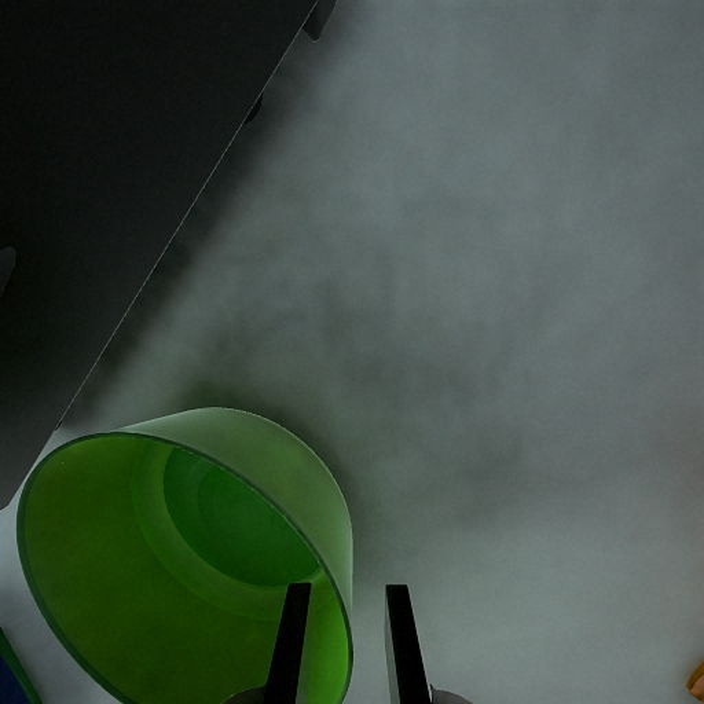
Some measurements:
1. Which is closer, the spot at (142, 556) or the spot at (492, 425), to the gripper fingertips?
the spot at (492, 425)
2. how much left or right till im lined up with the spot at (538, 200)
Measure in mm.
54 mm to the right
3. How big a vertical shift, in the gripper's own frame, aims the gripper at the spot at (538, 200) (mm)?
121 mm up
